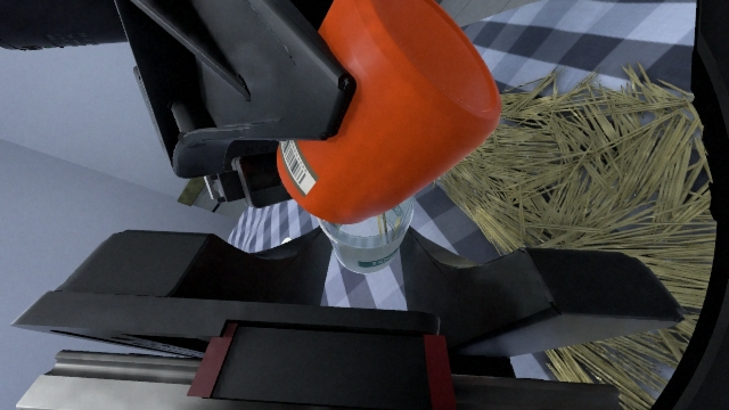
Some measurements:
Query: is the orange jar seen at (432,73) closer than 8.1 centimetres to the camera
Return JSON.
Result: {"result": true}
Query: is point (515,75) closer than 20 centimetres to the camera
Return JSON.
Result: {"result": false}
Query: is point (286,207) closer than 72 centimetres to the camera
Return JSON.
Result: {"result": true}
